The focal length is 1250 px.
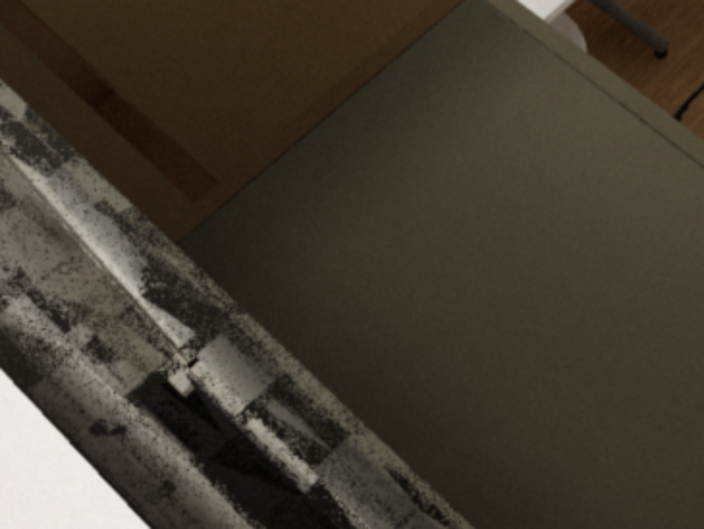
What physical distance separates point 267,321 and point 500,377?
193mm

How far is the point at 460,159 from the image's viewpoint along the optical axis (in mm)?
1051

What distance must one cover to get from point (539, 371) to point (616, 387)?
2.40 inches

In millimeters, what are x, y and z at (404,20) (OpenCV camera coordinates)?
(47, -216, 1125)

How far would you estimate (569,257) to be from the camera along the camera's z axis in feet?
3.25

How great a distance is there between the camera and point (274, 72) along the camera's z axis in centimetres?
112.7

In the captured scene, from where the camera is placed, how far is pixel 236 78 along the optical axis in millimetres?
1132

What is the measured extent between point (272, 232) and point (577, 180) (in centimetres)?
25.3

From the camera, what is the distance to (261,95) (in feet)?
3.67

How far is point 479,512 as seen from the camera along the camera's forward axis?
916 millimetres

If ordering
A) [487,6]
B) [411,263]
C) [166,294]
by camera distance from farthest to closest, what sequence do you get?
[487,6] → [411,263] → [166,294]

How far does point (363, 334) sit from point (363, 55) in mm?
266

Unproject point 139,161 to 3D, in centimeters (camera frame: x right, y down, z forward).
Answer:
(-17.4, -8.7, 111.3)

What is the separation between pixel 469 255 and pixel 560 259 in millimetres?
73

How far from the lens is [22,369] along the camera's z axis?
841 mm

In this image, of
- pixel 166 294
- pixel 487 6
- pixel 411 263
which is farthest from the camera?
pixel 487 6

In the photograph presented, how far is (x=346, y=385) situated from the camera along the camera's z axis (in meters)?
0.98

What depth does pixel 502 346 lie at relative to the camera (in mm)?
969

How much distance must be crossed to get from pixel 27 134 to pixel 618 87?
0.47m

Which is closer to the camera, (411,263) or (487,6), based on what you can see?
(411,263)

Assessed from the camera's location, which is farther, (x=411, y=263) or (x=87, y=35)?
(x=87, y=35)

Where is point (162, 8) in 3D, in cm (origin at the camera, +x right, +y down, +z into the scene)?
(-16.5, -22.9, 118.2)
